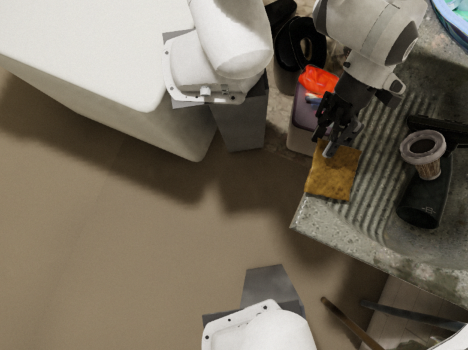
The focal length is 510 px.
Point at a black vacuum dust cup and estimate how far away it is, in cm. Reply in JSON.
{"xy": [419, 199], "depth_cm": 119.1}
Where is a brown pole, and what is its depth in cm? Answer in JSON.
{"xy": [377, 346], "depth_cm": 142.9}
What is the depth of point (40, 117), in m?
2.064
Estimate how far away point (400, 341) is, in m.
1.622
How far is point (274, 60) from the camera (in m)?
1.880
